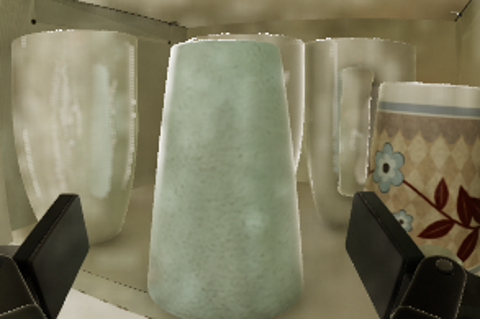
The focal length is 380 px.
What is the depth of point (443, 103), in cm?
16.4
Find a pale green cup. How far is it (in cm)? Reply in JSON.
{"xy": [249, 190], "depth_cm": 16.2}
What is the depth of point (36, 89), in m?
0.215
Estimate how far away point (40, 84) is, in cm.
21.4
